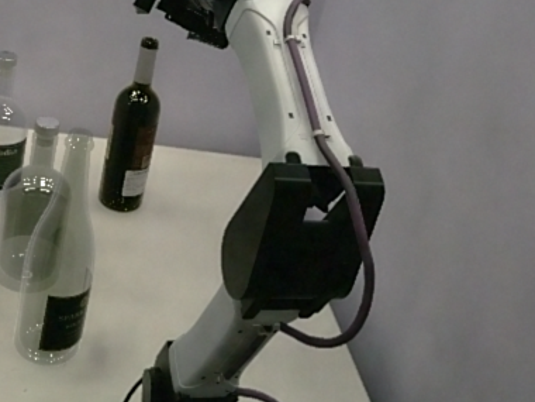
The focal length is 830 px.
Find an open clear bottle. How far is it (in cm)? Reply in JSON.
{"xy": [44, 313], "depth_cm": 96.0}
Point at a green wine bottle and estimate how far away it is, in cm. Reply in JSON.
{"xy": [118, 196], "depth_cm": 133.0}
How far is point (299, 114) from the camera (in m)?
0.639
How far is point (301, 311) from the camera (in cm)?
67.0
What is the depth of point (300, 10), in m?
0.717
